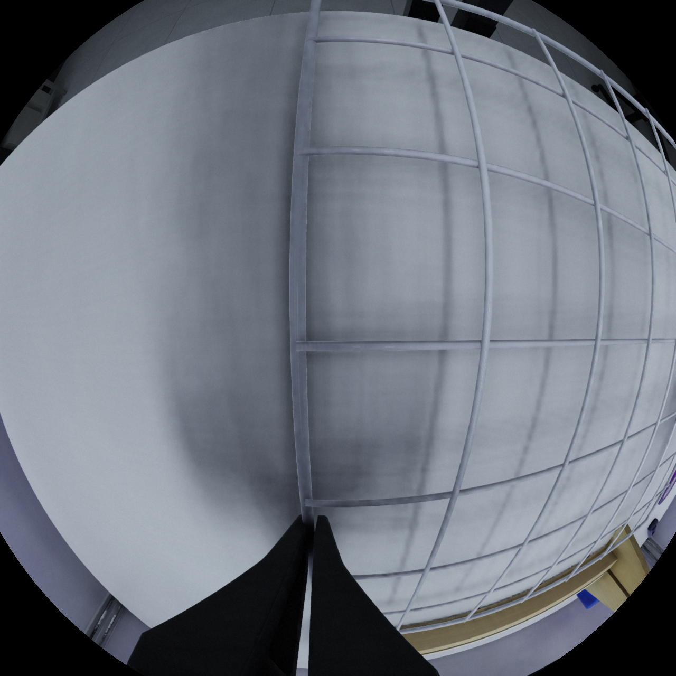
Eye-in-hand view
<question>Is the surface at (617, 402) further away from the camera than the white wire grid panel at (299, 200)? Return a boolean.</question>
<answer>true</answer>
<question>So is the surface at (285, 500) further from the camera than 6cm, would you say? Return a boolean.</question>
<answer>true</answer>
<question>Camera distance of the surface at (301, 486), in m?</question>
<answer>around 0.073m</answer>
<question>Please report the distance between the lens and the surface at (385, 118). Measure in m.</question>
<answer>around 0.073m</answer>
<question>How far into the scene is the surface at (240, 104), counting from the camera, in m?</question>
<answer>around 0.071m</answer>
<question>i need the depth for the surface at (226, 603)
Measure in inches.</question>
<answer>around 1.2in</answer>
